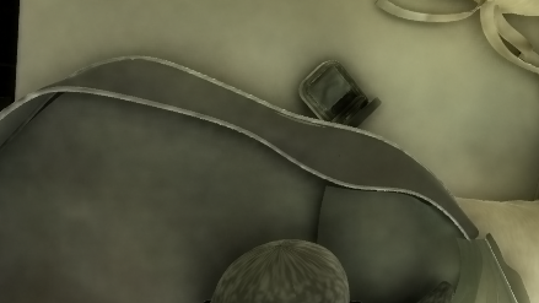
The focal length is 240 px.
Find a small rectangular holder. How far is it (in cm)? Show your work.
Position in the image: (339, 90)
Edge pixels: (312, 71), (362, 121)
Size in pixels = √((362 - 312)² + (121 - 71)²) = 71 px
Actual size ≈ 5.4 cm
Depth = focal length · actual size / size in pixels = 240 · 5.4 / 71 = 18.3 cm
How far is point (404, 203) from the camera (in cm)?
15.7
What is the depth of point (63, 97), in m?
0.144
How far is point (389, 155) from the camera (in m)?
0.174
